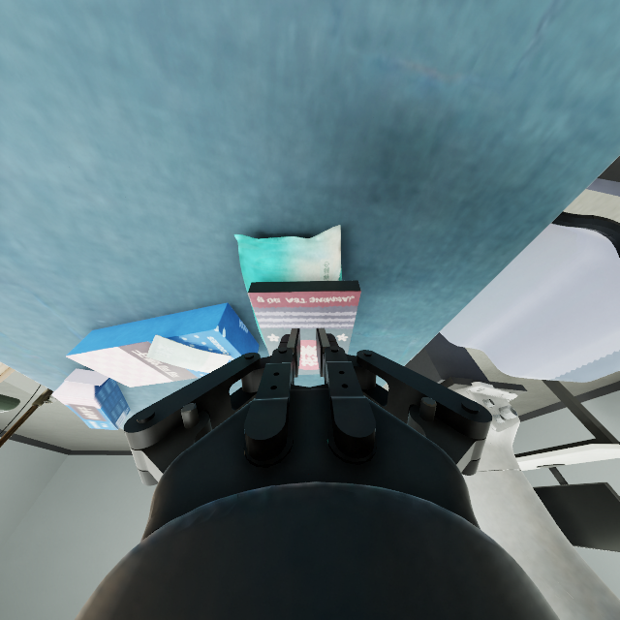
Input: Tell me by how much the long brown rod at pixel (17, 424) is farther from the camera than the spot at (137, 230). In mm, please.
Output: 461 mm.
Input: Is the spot at (211, 139) at less than 64 mm from the camera? Answer yes or no.
Output: No.
Input: How far away does the spot at (582, 18) sit from the point where this was shot? In mm, please.
Output: 104 mm.
Input: quick q: the spot at (479, 219) under 400 mm from the cam? Answer yes or no.
Output: Yes.
Input: Which one is less deep in the scene, the spot at (244, 312) or the spot at (487, 21)?
Output: The spot at (487, 21).
Input: What is the distance between the camera and the spot at (395, 35)? In mm, please.
Output: 106 mm.
